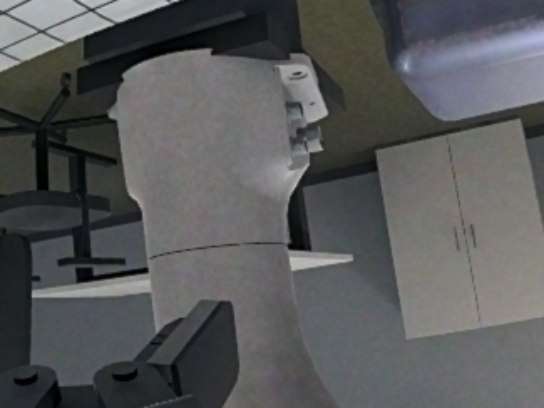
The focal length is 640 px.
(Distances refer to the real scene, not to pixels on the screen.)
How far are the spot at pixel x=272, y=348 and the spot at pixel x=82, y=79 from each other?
25.6 cm or so.
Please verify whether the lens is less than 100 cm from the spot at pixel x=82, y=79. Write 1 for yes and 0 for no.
1
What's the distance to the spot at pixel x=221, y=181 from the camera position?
I'd say 45.0 cm.
